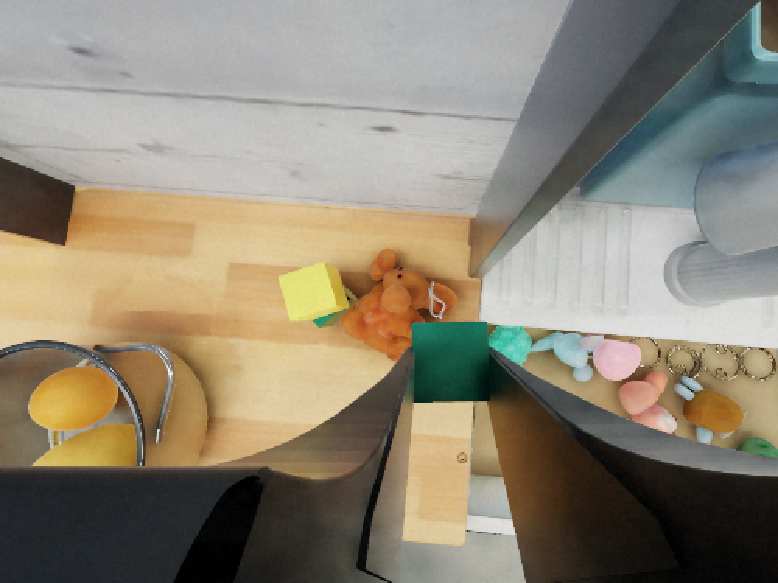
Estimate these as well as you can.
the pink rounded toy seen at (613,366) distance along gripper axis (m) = 0.09
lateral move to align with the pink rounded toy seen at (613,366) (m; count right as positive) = 0.17
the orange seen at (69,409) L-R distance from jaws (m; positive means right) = -0.24
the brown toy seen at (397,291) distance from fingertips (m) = 0.07
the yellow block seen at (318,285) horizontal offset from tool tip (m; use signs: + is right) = -0.07
